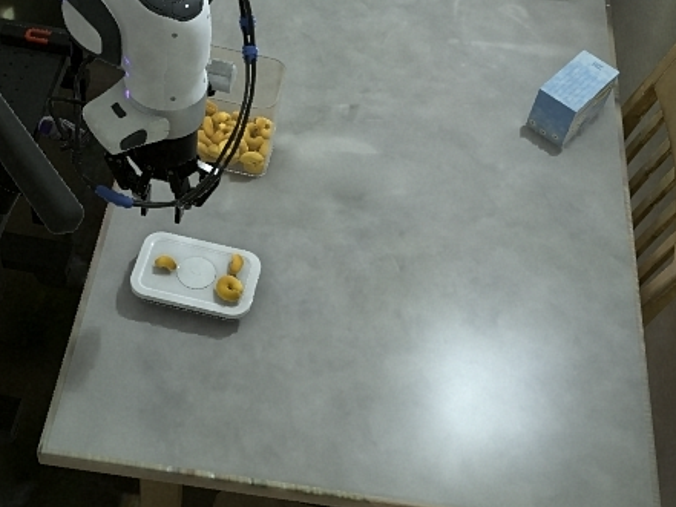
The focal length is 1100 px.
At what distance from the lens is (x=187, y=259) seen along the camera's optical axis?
1.46 meters

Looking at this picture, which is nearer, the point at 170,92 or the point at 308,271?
the point at 170,92

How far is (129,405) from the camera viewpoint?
135.4 centimetres

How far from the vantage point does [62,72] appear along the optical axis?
5.568ft

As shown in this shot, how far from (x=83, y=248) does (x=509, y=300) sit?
3.867 ft

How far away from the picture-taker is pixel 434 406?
1412mm

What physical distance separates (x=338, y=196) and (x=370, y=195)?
0.157 ft

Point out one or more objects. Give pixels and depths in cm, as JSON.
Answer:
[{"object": "white lid", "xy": [177, 293], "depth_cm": 142.3}, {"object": "blue tea box", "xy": [592, 89], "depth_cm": 168.5}]

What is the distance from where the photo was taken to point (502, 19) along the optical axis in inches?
73.94

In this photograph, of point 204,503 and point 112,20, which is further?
point 204,503

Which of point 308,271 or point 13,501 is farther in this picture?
point 13,501

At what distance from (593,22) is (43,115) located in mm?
942

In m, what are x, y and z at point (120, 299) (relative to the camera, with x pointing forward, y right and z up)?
(1.442, -0.286, -0.060)

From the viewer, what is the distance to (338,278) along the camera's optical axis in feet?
4.96

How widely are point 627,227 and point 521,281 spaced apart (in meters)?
0.20

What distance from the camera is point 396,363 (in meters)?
1.44

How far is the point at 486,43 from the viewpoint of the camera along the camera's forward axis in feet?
6.02

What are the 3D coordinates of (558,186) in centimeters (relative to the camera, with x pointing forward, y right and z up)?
(166.6, 33.1, 10.1)
